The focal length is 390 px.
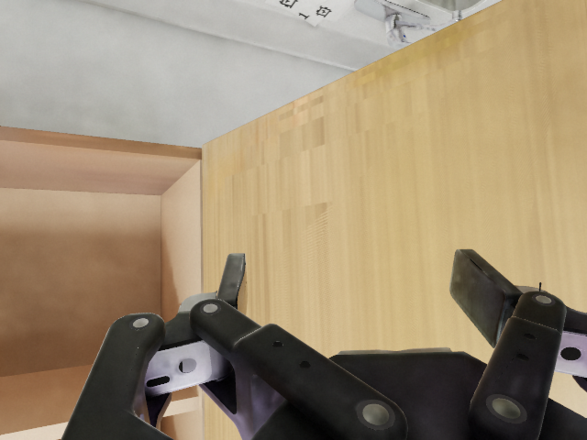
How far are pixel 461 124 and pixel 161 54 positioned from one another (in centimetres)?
81.6

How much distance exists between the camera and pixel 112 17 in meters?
0.859

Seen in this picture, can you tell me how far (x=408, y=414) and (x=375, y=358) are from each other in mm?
18

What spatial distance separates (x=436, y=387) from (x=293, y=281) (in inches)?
12.70

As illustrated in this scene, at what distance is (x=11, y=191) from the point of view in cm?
73.0

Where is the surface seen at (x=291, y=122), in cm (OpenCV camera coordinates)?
(-0.2, -10.6, 42.2)

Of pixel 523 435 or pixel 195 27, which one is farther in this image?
pixel 195 27

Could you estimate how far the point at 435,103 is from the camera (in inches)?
11.78

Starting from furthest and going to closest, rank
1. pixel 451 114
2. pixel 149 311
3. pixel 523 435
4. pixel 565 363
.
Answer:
pixel 149 311
pixel 451 114
pixel 565 363
pixel 523 435

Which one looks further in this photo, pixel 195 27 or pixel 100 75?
pixel 195 27

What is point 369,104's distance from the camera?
1.134 ft

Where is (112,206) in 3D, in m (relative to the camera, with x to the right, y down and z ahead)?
(-0.377, -0.028, 0.810)

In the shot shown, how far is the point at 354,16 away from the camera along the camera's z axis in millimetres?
1075

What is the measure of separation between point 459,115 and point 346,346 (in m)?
0.215

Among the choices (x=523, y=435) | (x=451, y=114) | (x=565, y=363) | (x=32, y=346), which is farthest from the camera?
(x=32, y=346)

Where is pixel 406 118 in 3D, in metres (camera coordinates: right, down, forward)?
(0.092, -0.083, 0.317)

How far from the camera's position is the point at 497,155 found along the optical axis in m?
0.264

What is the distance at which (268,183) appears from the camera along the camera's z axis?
0.446m

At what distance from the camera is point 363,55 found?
3.886 ft

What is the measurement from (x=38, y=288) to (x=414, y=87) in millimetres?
752

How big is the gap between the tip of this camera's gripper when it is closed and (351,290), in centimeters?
18.5

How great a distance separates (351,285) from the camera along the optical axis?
350 mm

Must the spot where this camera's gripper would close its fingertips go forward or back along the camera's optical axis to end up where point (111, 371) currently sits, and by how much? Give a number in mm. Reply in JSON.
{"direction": "back", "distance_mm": 85}

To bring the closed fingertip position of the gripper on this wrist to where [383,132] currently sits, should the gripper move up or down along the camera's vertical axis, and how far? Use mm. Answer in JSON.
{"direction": "up", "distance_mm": 91}

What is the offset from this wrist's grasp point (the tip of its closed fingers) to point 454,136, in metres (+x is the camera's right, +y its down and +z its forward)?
(0.096, -0.078, 0.113)

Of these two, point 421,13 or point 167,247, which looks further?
point 421,13

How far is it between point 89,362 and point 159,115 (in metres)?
0.538
